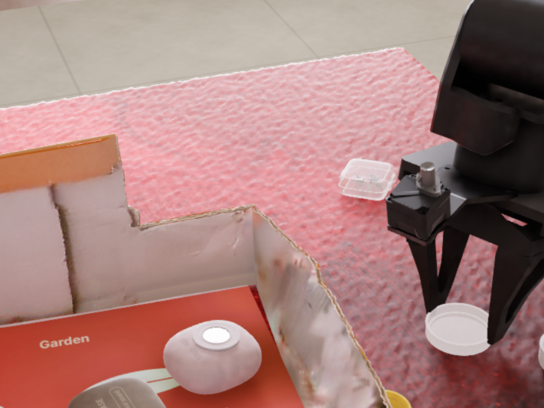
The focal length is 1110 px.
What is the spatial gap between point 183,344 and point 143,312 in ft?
0.26

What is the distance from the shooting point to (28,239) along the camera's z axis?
67.5cm

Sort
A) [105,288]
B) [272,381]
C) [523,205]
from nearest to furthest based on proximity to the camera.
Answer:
[523,205] < [272,381] < [105,288]

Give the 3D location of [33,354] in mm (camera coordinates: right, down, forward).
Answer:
(-145, 91, 673)

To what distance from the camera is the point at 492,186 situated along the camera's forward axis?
2.042ft

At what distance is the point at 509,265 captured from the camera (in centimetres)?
62.3

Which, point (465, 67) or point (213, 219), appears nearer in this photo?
point (465, 67)

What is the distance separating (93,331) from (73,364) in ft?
0.11

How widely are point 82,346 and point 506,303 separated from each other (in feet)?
0.84

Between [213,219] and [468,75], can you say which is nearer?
[468,75]

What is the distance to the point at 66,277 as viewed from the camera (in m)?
0.69

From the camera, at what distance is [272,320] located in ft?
2.29

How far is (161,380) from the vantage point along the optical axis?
25.68 inches

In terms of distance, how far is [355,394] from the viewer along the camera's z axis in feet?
1.96

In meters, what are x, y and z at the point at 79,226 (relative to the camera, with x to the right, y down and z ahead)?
(-0.118, 0.014, 0.680)

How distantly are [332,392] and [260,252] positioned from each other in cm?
13.0

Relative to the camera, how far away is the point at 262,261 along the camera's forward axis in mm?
714
